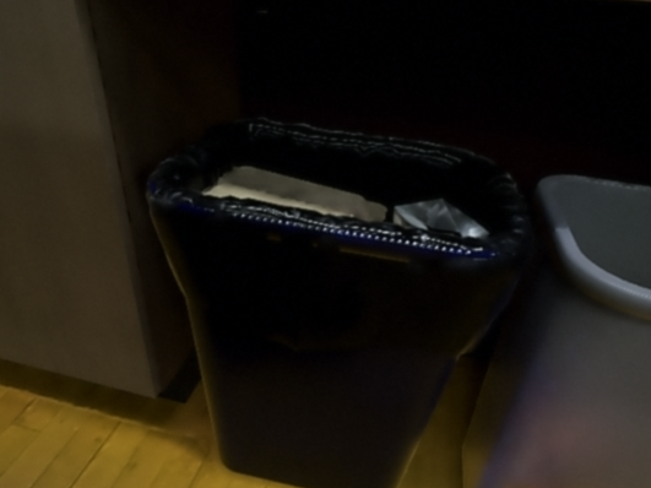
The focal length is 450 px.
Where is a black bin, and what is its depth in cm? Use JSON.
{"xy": [307, 303], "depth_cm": 46.4}
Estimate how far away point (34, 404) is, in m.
0.83
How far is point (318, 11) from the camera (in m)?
0.87
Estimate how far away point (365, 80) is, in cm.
74.5
